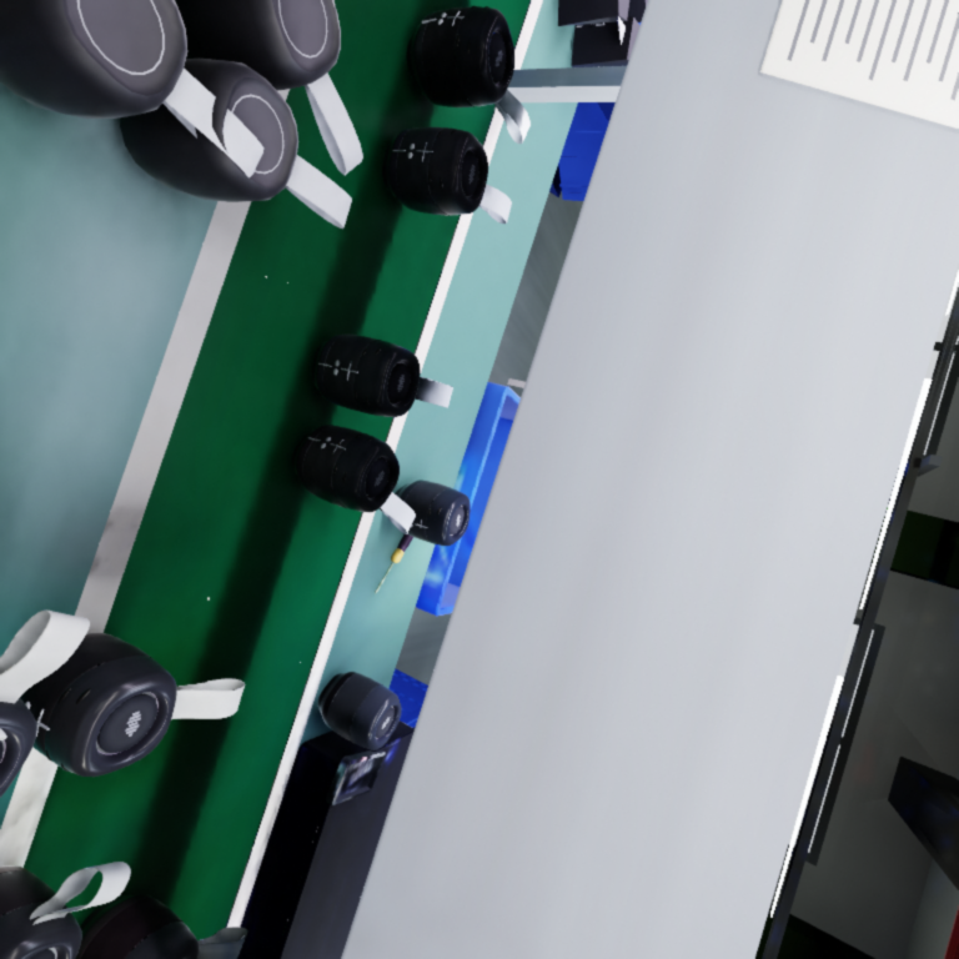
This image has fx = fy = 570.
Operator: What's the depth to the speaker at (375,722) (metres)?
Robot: 1.063 m.
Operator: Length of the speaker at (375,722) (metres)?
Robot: 0.166 m.
